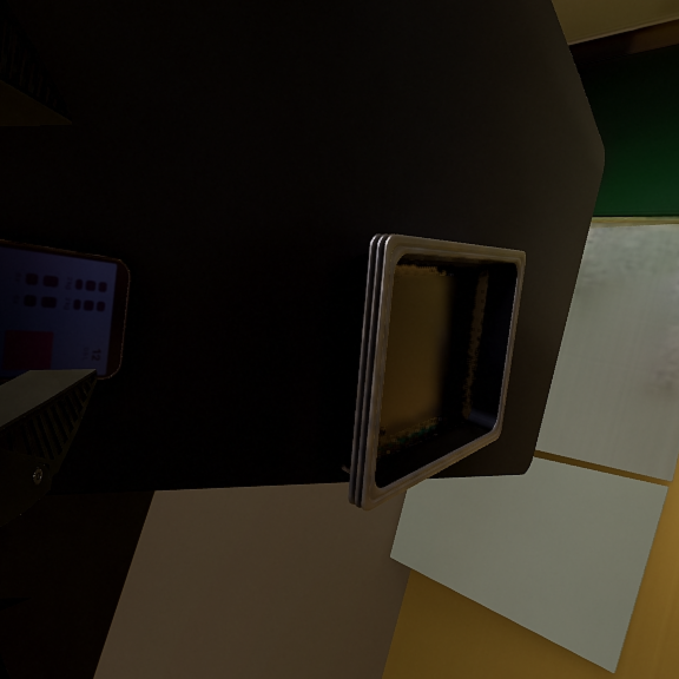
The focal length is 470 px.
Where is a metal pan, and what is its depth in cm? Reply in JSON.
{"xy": [429, 336], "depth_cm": 57.3}
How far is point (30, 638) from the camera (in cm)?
67.9
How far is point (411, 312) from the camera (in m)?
0.536
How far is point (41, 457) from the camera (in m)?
0.147
